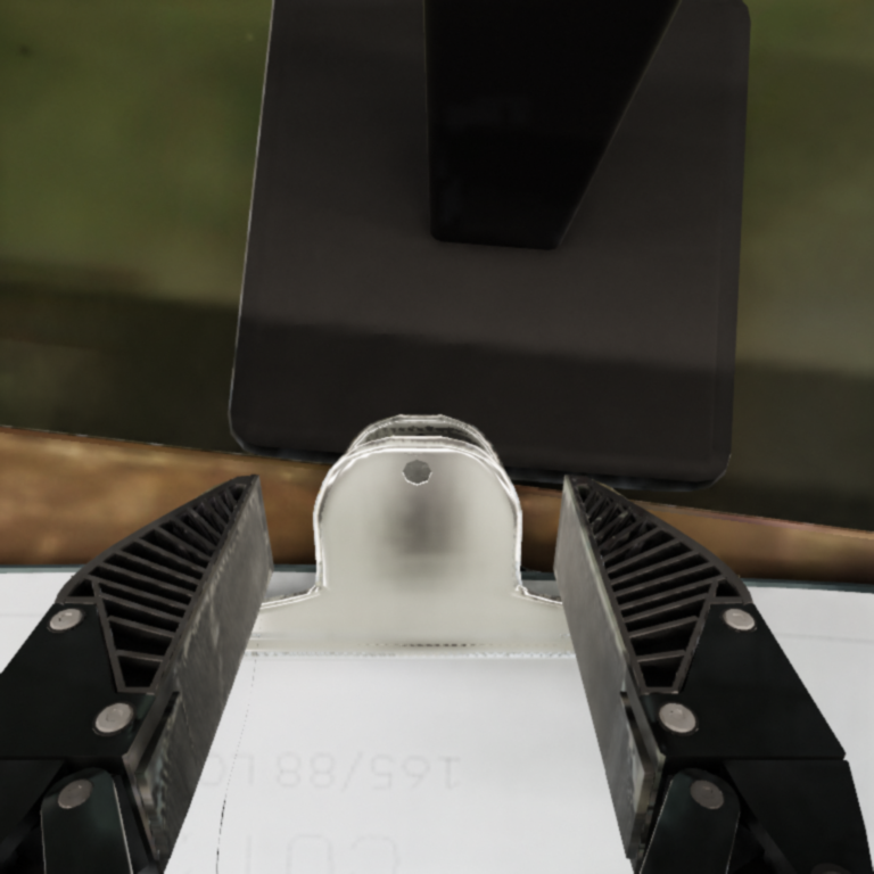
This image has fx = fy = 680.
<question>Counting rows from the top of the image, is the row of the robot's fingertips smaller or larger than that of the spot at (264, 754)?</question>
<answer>Smaller.</answer>
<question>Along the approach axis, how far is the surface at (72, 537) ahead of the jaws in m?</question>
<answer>0.020</answer>
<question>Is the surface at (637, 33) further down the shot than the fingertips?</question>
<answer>No.</answer>
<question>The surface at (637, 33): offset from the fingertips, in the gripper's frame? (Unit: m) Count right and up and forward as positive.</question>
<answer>+0.125, +0.118, +0.330</answer>
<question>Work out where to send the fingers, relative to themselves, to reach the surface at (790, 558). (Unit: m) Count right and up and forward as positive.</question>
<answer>+0.104, -0.029, +0.017</answer>
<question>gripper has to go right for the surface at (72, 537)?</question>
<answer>No.</answer>
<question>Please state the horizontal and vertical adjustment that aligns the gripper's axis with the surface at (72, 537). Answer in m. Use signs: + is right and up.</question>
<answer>-0.096, -0.024</answer>
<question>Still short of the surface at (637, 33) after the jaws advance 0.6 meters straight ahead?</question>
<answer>No.</answer>
